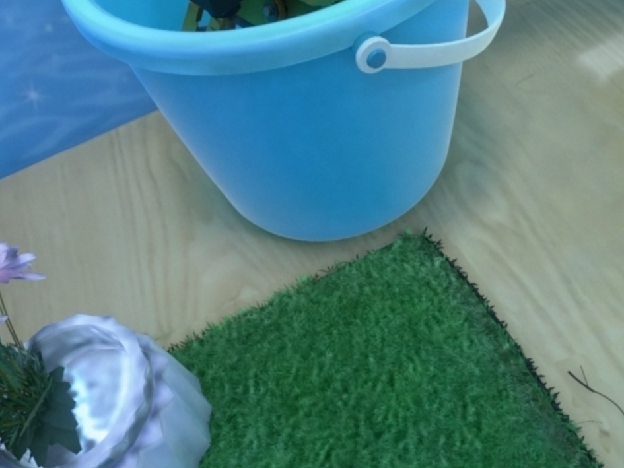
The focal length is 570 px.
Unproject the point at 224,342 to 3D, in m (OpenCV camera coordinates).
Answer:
(-0.054, 0.067, 0.349)

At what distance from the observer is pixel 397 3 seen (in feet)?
0.72

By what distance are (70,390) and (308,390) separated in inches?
4.90

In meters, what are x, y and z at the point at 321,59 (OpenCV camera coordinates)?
(0.004, -0.073, 0.240)

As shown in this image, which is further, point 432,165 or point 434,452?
point 432,165

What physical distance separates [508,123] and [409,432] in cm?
23.0

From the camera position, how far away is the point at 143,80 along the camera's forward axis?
0.29 m

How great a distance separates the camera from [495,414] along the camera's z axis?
28.9 cm

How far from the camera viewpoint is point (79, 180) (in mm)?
462

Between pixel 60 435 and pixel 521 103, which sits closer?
pixel 60 435

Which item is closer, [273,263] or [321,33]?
[321,33]

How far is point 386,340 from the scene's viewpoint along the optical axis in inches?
12.72

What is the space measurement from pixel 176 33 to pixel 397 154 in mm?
133

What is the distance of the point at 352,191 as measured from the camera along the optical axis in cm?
32.1

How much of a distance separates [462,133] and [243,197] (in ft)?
0.56

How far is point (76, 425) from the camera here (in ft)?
0.85

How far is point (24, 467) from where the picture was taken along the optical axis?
0.809ft
